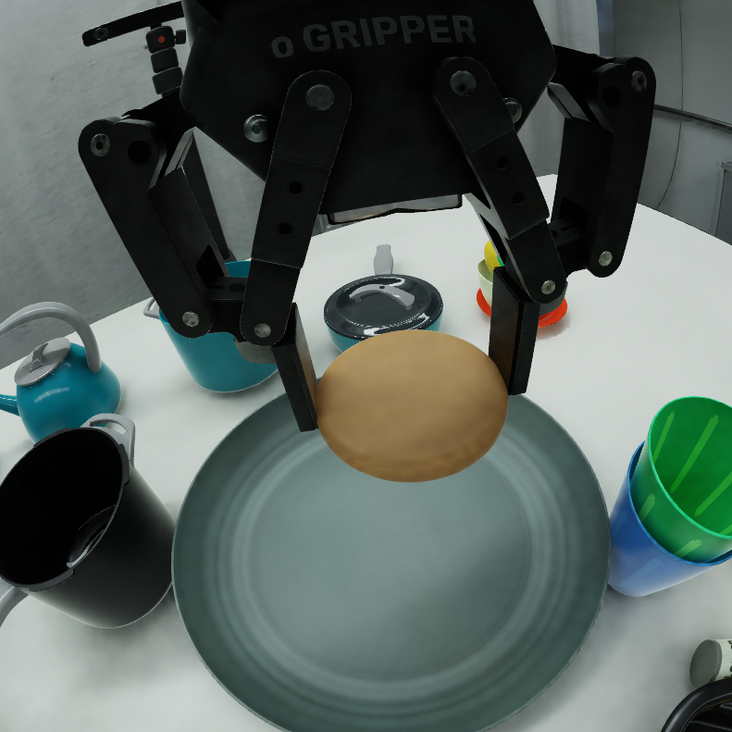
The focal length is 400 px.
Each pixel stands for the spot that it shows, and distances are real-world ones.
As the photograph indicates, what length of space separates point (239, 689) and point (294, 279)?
0.187 meters

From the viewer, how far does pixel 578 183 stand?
9.2 cm

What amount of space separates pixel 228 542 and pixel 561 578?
201mm

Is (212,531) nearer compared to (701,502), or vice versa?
(701,502)

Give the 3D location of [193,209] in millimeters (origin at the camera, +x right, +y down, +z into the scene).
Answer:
(-46, -42, 96)

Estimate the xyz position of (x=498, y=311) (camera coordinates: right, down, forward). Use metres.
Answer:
(0.043, -0.017, 0.125)

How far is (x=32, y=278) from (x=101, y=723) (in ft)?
3.342

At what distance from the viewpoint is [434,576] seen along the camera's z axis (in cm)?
20.7

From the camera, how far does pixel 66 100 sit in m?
0.579

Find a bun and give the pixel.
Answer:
[397, 434]

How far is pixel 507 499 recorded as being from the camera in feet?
0.781

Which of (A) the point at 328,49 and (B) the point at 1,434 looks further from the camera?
(B) the point at 1,434

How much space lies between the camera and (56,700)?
0.140m

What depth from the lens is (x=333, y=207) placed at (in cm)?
8.4

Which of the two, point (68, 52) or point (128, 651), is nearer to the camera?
point (128, 651)

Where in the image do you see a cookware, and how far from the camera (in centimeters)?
[382, 294], 39.3 centimeters

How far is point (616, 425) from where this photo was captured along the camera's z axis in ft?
0.894

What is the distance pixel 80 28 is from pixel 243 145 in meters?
1.003

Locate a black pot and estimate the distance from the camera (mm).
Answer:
[85, 547], 232 mm

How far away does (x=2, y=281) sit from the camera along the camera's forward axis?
711 mm

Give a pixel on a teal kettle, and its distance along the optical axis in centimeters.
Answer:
(63,393), 29.3 centimeters
